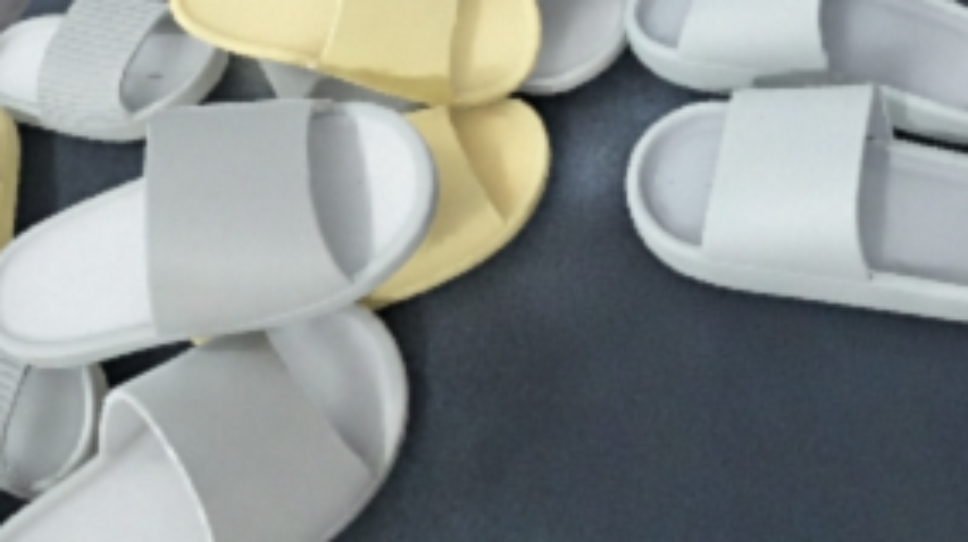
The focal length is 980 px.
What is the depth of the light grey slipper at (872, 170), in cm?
48.8
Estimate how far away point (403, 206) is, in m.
0.47
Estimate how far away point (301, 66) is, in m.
0.59
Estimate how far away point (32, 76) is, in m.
0.69
